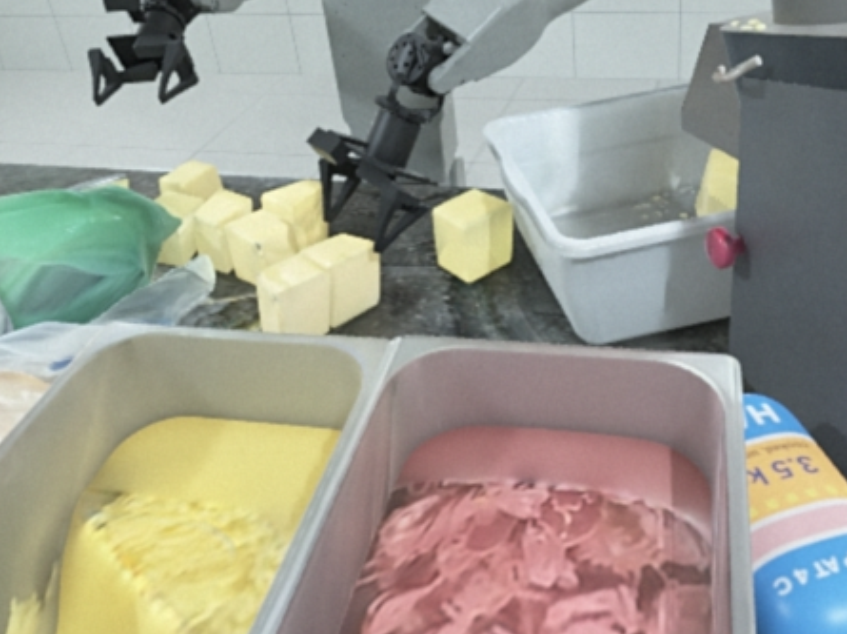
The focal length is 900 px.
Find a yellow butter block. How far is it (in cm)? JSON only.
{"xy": [482, 221], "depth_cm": 111.6}
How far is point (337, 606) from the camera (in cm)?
57.9
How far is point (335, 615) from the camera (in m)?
0.58
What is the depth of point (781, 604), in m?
0.59
